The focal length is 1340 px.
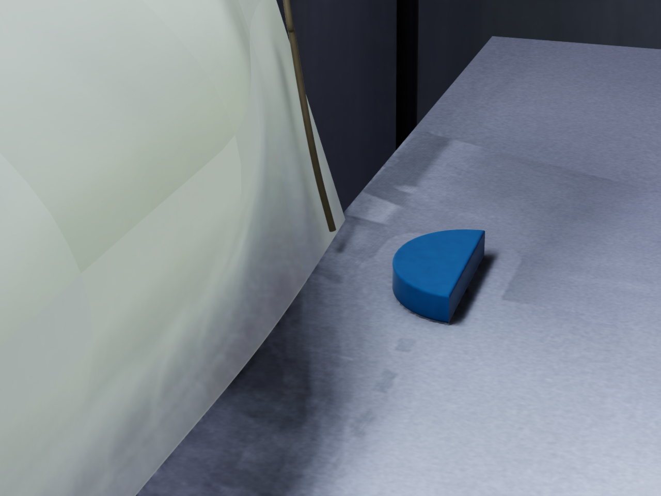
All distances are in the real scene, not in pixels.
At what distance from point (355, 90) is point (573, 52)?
492 millimetres

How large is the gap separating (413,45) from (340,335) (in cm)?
62.6

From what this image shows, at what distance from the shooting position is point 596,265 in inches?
26.51

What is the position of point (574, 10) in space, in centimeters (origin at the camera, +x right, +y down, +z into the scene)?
(26.5, -25.8, 146.0)

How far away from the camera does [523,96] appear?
0.892 metres

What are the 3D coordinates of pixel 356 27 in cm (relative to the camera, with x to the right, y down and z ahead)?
(2.7, -23.1, 141.0)

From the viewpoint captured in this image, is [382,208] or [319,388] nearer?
[319,388]

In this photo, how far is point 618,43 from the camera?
148.6cm

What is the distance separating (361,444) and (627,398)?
0.117 metres

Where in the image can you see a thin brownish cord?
[309,138]

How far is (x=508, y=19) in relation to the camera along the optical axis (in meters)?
1.452

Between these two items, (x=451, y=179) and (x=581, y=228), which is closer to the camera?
(x=581, y=228)

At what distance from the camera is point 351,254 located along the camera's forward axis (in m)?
0.689

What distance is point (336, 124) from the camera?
143.5 centimetres

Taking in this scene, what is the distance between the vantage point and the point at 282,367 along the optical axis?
0.591 m

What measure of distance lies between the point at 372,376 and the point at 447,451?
0.207 feet

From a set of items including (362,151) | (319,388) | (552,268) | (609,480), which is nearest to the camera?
(609,480)

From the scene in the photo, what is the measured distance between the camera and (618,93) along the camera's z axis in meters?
0.896
